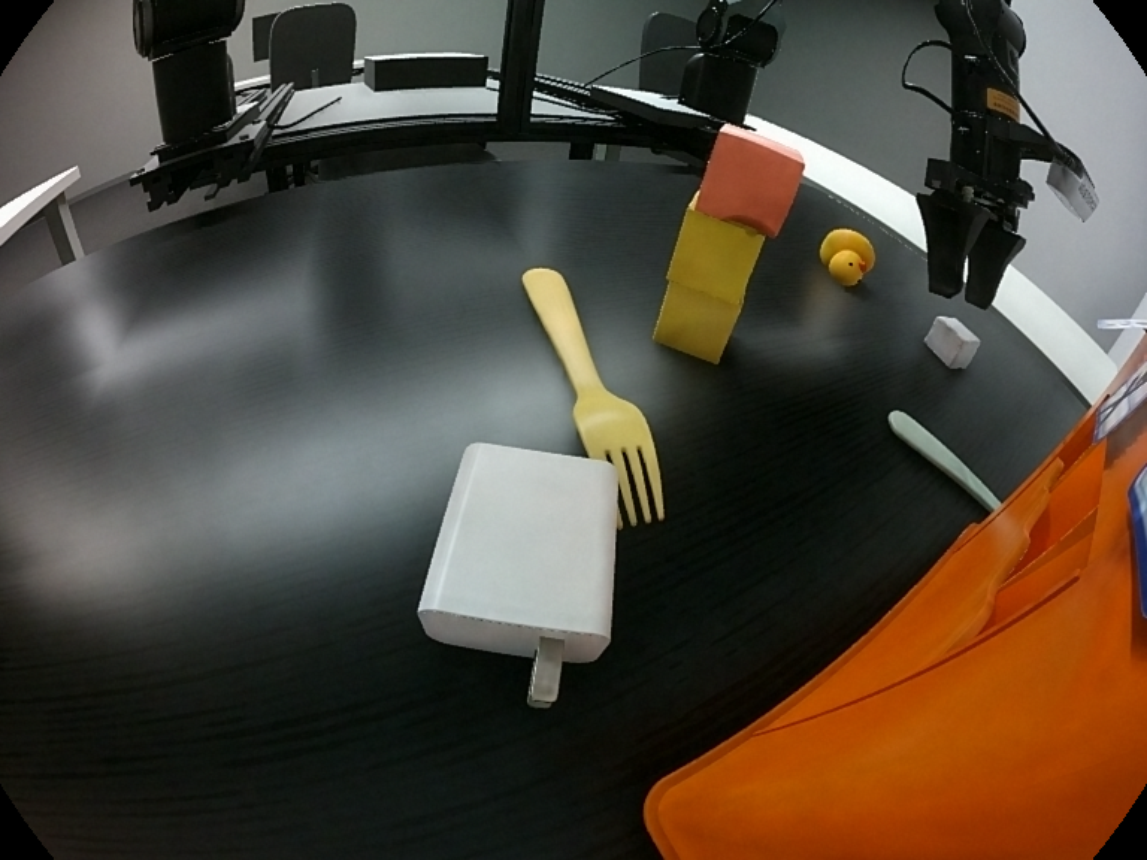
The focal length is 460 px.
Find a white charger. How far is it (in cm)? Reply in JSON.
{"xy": [548, 554], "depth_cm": 10.5}
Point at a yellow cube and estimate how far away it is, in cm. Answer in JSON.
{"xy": [692, 311], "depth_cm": 19.9}
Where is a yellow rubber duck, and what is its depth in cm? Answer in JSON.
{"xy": [846, 257], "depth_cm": 30.4}
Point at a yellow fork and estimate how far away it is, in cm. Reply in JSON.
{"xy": [599, 409], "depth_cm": 16.2}
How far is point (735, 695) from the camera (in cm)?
11.1
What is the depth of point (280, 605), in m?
0.109
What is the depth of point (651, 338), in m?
0.220
